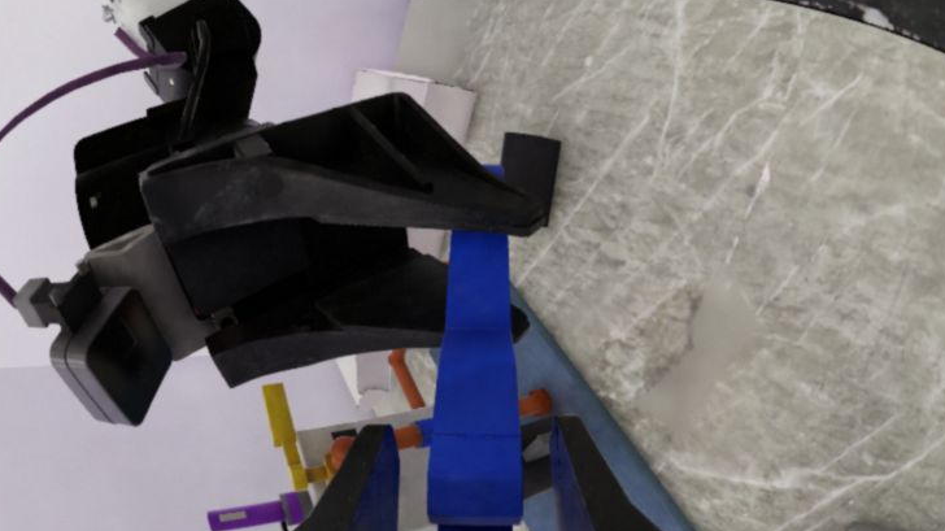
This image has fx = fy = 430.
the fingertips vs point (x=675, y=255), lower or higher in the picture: Lower
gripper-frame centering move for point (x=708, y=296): Right by 14 centimetres, then down by 2 centimetres
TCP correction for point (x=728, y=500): Right by 16 centimetres, then down by 15 centimetres
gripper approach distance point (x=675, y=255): 19 centimetres
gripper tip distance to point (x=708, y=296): 22 centimetres
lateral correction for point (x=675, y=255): Right
